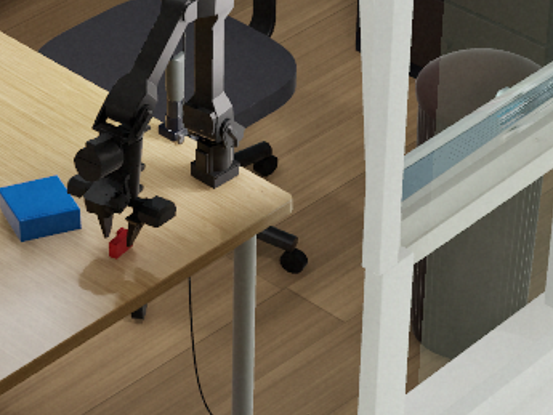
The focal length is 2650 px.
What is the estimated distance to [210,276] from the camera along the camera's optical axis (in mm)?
5646

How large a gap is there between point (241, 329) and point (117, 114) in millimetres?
608

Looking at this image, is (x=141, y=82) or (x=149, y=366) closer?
(x=141, y=82)

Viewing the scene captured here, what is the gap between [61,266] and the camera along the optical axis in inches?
174.64

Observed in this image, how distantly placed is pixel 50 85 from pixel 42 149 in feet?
0.69

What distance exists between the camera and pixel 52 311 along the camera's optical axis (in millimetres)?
4336

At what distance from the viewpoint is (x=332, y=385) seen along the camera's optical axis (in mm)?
5359

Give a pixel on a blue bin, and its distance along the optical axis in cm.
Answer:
(36,213), 448.0 cm

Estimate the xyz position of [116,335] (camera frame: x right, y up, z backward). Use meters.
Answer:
(-0.332, -0.265, -5.475)

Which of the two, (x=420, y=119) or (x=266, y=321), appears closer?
(x=420, y=119)

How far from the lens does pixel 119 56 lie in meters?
5.54

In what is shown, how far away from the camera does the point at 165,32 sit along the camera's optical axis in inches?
170.59

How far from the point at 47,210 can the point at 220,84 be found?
36.5 centimetres

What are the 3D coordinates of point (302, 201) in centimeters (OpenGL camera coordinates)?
(5.7, 1.4, -587.7)

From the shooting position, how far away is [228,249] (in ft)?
14.84

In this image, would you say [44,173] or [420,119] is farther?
[420,119]

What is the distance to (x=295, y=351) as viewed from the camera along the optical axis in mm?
5444

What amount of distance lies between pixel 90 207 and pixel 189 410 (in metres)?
1.02
